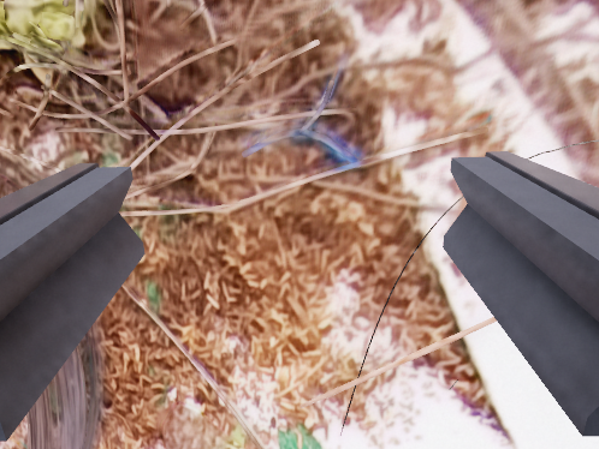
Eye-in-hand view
Prompt: The spot at <206, 378> nearer to the lens than the spot at <106, 258>?
Response: no

Prompt: Where along the depth axis is the long thin stick located at <401, 361>, counting from the camera? A rough figure will do.
Response: 9 inches

Prompt: If you measured straight from the spot at <206, 378> to the long thin stick located at <401, 361> with a ruler, what would you get? A rough figure will do.
Response: 4 inches

Prompt: Find the depth of the spot at <7, 391>. A rough figure will do.
Response: 2 inches

